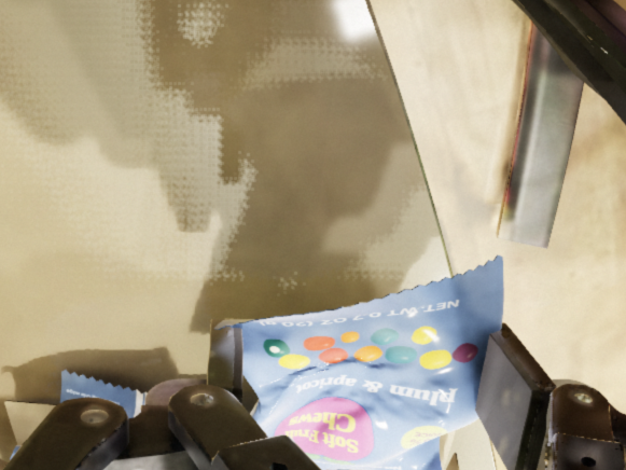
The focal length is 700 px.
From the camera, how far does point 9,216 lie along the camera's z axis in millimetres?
184

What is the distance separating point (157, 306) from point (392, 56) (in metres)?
1.00

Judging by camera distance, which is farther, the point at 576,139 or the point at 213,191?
the point at 576,139

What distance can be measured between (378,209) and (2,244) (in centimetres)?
10.8

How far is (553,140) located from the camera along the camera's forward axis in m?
1.16

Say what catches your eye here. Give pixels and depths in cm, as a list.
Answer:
- blue snack packet (404, 368): 16.1 cm

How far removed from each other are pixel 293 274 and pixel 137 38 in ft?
0.27

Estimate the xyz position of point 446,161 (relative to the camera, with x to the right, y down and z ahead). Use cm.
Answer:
(24.6, -13.7, 127.9)

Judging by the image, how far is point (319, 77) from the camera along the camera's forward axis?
16.7cm

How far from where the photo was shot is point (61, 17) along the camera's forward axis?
0.15 meters

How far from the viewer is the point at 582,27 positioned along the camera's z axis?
0.08m

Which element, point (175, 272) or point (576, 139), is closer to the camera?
point (175, 272)

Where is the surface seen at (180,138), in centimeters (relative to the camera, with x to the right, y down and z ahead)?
(-3.3, -2.5, 17.4)

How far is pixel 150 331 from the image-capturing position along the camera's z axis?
0.22 metres

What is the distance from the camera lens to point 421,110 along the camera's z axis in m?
1.21

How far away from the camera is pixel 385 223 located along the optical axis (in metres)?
0.20

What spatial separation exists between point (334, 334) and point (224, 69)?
67mm
